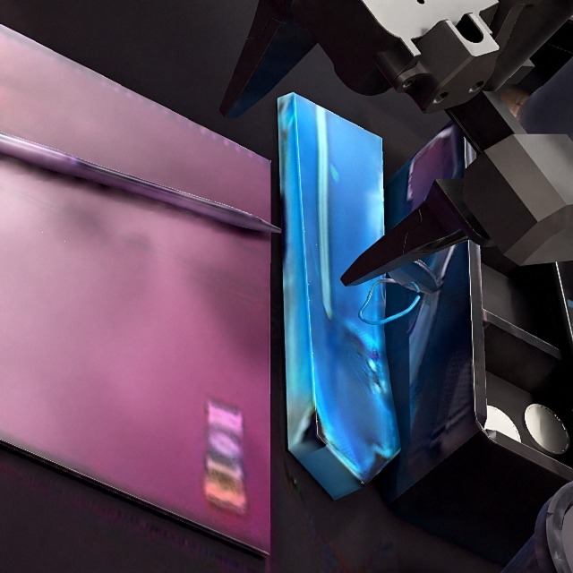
deeper object, pixel [543, 54] vs the pen near [147, 191] = pixel [543, 54]
deeper object, pixel [245, 166] vs pixel [520, 40] = pixel [245, 166]
the silver coin near [543, 423] distance from viewpoint = 92.7 centimetres
